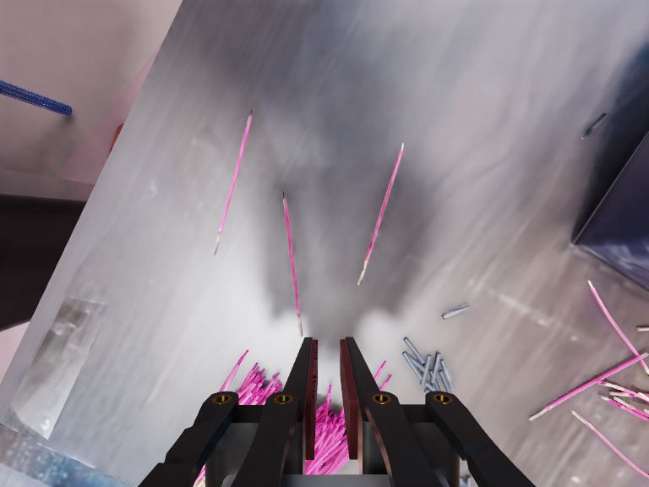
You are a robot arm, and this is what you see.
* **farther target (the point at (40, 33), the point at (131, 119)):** point at (40, 33)
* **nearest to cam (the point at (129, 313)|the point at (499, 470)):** point at (499, 470)
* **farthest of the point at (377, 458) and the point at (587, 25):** point at (587, 25)
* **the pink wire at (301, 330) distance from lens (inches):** 8
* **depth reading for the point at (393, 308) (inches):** 8
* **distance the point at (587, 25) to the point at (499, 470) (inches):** 10
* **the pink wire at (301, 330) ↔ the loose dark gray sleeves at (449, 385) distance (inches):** 4
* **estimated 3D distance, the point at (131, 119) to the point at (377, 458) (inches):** 9
